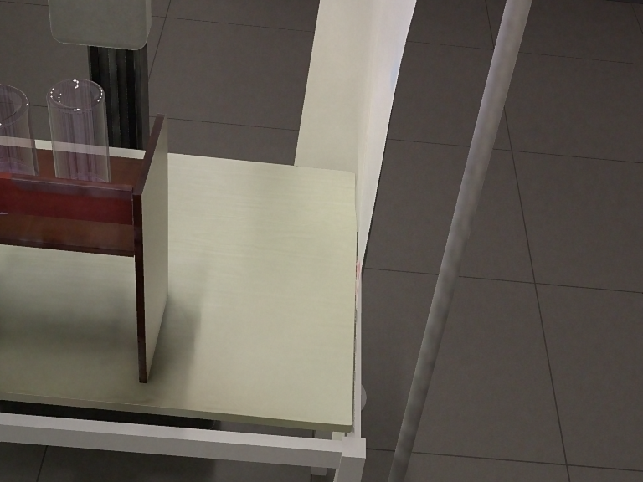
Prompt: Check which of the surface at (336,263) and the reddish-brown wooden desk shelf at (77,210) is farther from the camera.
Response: the surface at (336,263)

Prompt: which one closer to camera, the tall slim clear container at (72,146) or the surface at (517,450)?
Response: the tall slim clear container at (72,146)

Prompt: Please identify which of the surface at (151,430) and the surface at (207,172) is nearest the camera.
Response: the surface at (151,430)

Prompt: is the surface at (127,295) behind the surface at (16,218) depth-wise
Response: yes

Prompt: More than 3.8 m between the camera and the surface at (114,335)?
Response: no

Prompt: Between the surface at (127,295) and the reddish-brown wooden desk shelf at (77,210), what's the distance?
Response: 0.38 m

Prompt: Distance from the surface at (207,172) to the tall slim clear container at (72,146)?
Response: 0.62 m

